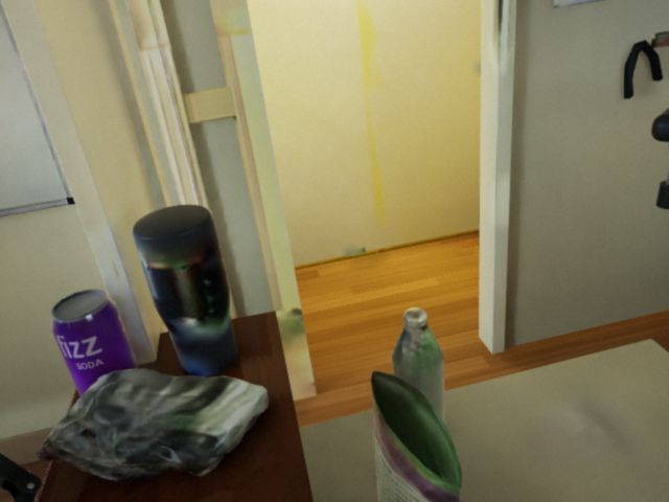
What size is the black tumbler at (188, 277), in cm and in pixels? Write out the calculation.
Actual size ≈ 20.0 cm
Endpoints: (166, 207), (219, 373)
Size in the image = √((219 − 166)² + (373 − 207)²) = 174 px
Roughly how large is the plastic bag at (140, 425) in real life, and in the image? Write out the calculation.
Actual size ≈ 16.9 cm
Endpoints: (62, 418), (242, 436)
Size in the image = √((242 − 62)² + (436 − 418)²) = 181 px
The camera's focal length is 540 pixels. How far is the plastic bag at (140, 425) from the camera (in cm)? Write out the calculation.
Depth = focal length × actual size / size in the image = 540 × 16.9 / 181 = 50.4 cm
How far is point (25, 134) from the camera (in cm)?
151.8
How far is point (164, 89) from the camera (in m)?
1.534
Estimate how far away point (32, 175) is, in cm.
156.9
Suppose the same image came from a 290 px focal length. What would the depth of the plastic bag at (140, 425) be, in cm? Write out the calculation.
Depth = focal length × actual size / size in the image = 290 × 16.9 / 181 = 27.1 cm
